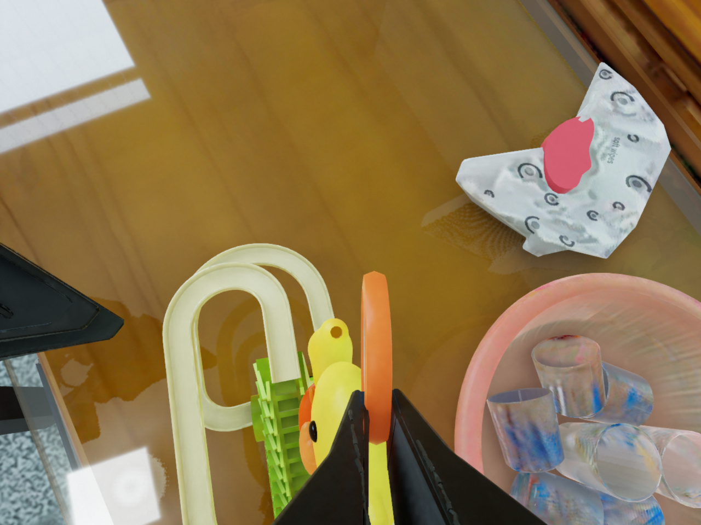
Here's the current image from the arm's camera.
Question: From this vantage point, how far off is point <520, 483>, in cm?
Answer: around 35.8 centimetres

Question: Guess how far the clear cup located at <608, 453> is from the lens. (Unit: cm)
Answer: around 37.1 centimetres

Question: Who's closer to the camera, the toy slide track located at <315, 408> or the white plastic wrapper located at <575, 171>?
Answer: the toy slide track

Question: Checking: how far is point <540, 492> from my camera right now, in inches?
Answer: around 13.1 inches

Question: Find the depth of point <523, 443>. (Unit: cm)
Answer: around 34.4 centimetres

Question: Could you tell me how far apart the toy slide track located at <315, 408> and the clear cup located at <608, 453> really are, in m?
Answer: around 0.311 metres

